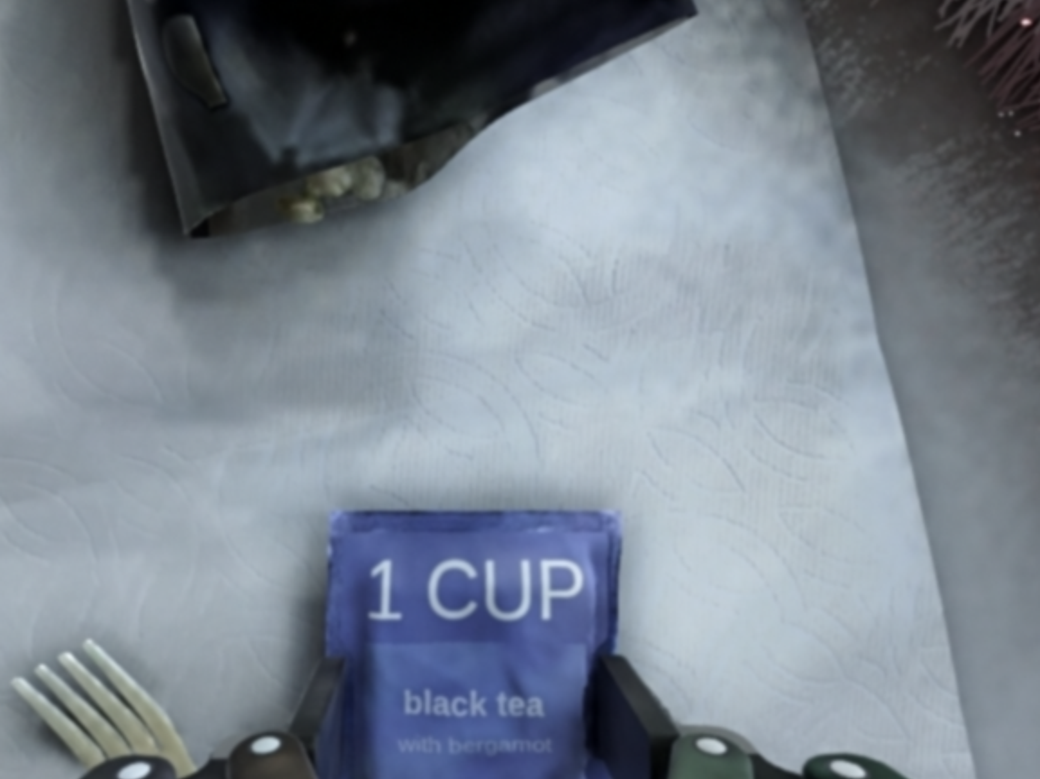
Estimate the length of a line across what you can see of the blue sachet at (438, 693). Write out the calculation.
Physical size ~ 5.7 cm
Opposite edges: (346, 692), (598, 695)
Size in pixels = sqrt((598 - 346)**2 + (695 - 692)**2) = 252 px
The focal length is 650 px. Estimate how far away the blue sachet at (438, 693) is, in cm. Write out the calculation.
Depth = focal length * physical size / size in pixels = 650 * 5.7 / 252 = 14.7 cm
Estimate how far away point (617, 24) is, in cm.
11.0
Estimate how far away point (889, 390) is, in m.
0.159
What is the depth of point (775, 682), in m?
0.158
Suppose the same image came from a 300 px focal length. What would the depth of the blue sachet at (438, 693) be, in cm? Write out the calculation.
Depth = focal length * physical size / size in pixels = 300 * 5.7 / 252 = 6.8 cm
